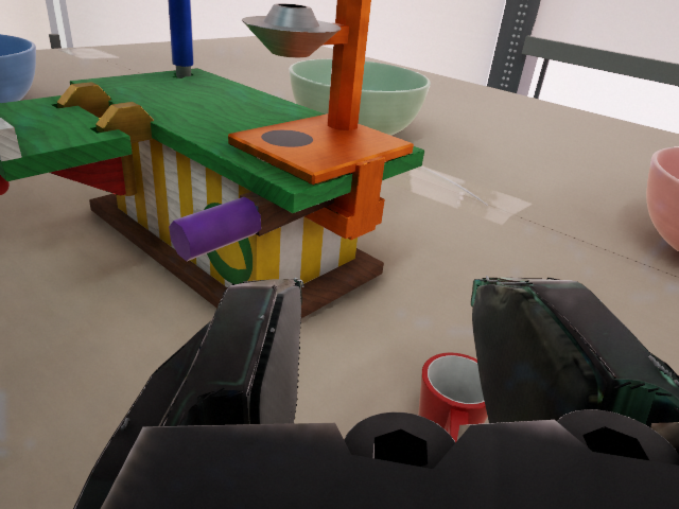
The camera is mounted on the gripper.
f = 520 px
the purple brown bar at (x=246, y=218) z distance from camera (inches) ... 7.4
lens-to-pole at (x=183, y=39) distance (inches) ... 11.9
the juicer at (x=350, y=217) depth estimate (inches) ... 8.3
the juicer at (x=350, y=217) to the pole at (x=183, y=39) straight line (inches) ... 6.8
